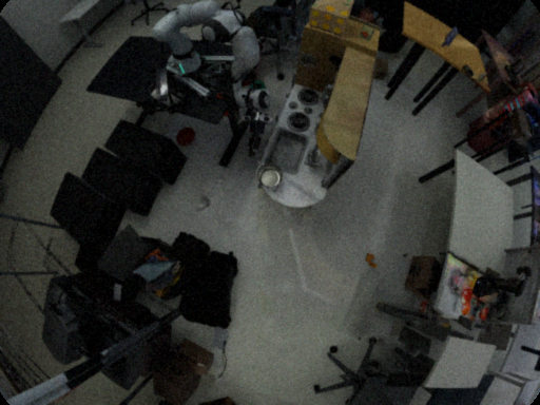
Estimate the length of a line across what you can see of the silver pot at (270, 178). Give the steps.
Physical size ≈ 13.5 cm
Edges: (262, 186), (277, 164)
Size in pixels = √((277 - 262)² + (186 - 164)²) = 27 px
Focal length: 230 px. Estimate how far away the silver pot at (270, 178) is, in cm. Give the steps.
Depth = focal length × physical size / size in pixels = 230 × 13.5 / 27 = 115.0 cm
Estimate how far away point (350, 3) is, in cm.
72.4
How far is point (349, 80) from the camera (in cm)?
84.2
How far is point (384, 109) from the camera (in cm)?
194.9
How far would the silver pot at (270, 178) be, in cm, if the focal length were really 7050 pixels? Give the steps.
Depth = focal length × physical size / size in pixels = 7050 × 13.5 / 27 = 3525.0 cm
